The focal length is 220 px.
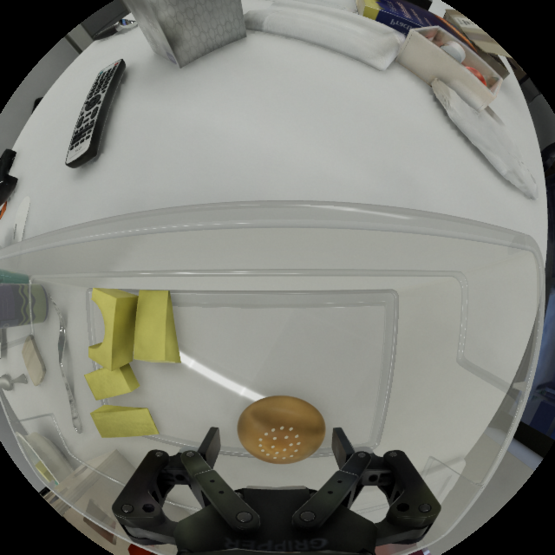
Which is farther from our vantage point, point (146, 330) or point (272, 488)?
point (146, 330)

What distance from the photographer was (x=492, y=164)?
156 mm

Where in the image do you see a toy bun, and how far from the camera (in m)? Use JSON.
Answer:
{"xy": [265, 434], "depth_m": 0.135}

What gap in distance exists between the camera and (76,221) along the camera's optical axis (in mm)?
170

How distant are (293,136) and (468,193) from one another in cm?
19.1

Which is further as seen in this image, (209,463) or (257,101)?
(257,101)

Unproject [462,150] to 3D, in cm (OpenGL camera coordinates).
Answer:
(21.4, 14.7, -16.2)

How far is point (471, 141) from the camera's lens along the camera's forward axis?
16.0 centimetres

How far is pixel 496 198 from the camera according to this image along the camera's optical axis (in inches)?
6.27

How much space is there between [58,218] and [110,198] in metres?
0.103

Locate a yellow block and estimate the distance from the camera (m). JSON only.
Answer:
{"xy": [122, 342], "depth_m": 0.142}

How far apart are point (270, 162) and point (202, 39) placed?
0.217 metres

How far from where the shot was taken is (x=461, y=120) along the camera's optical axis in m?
0.145

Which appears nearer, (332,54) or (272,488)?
(272,488)

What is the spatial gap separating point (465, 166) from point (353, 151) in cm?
14.3

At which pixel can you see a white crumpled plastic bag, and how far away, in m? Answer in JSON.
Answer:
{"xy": [448, 98], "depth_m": 0.140}

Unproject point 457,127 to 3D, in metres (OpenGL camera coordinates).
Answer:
(0.222, 0.185, -0.163)

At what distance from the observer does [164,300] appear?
0.153 metres

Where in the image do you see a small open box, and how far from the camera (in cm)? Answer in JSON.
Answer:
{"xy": [427, 78], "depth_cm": 15.8}

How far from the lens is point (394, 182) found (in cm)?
16.3

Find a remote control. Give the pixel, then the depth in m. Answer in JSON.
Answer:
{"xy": [93, 114], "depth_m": 0.150}

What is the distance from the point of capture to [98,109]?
5.95 inches

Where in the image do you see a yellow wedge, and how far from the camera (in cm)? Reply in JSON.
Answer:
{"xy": [148, 322], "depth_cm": 14.7}
